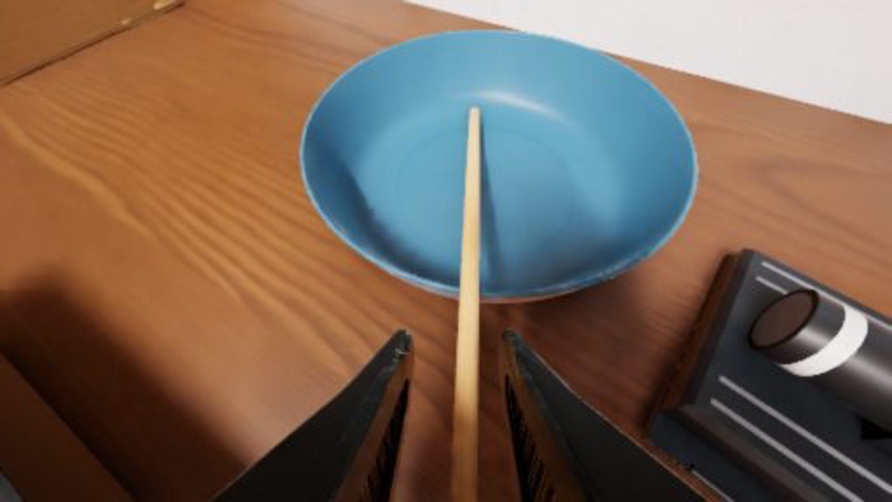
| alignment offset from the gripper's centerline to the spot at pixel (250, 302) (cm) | left 11.3, then down 3.7 |
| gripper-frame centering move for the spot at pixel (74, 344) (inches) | left 7.8, then down 1.9 |
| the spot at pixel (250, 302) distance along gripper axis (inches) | 2.6 |
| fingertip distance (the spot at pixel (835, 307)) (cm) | 13.1 |
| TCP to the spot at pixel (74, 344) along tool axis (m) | 0.045 |
